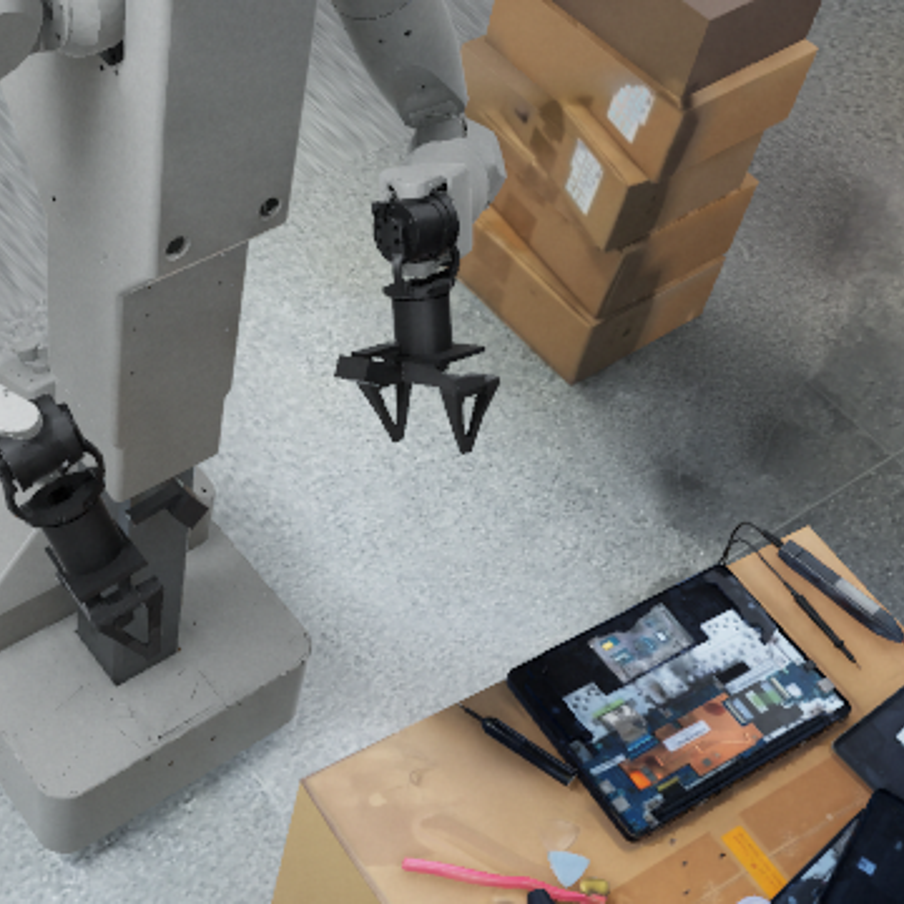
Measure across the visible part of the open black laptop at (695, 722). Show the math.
True size ≈ 20.9 cm
Edges: (627, 608), (732, 785)
Size in the image = √((732 - 627)² + (785 - 608)²) = 206 px
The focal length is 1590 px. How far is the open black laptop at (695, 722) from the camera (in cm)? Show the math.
Depth = focal length · true size / size in the image = 1590 · 20.9 / 206 = 161.3 cm
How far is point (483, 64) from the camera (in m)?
3.083
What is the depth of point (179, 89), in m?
1.483
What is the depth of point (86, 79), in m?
1.582
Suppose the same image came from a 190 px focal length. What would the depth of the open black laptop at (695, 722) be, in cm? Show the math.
Depth = focal length · true size / size in the image = 190 · 20.9 / 206 = 19.3 cm
